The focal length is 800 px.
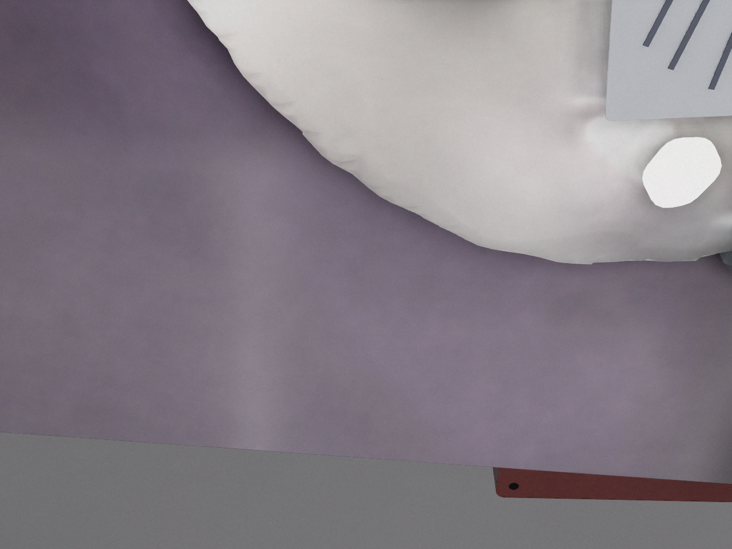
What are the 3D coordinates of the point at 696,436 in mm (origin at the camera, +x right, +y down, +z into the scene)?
(139, 68, 338)

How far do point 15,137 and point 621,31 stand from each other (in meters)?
0.194

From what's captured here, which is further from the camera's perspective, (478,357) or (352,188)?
(478,357)

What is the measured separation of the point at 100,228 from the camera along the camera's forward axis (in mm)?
287

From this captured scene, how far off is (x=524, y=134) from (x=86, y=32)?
0.137 metres

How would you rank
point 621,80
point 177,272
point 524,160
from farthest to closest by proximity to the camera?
point 177,272
point 524,160
point 621,80

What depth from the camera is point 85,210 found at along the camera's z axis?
28.3cm

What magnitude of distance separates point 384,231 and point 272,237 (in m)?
0.040

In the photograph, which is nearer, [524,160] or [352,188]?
[524,160]

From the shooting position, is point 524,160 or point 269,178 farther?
point 269,178

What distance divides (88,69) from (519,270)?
162 millimetres

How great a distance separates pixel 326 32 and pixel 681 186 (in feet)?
0.354

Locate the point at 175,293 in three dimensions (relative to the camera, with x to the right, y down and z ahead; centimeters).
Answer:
(-7.2, 0.7, 30.2)

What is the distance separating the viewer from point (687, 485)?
970 millimetres

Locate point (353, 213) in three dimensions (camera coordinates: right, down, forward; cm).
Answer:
(-0.5, -2.2, 28.1)

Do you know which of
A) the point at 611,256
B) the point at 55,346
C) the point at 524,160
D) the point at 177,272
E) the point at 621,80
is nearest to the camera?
the point at 621,80

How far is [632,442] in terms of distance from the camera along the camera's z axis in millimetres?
341

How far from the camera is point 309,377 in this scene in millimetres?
325

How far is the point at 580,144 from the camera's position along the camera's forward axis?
0.763ft

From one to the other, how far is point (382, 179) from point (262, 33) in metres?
0.056

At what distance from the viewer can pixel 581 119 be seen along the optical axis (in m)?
0.229

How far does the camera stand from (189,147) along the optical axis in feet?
0.880

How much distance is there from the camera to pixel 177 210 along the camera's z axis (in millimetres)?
282
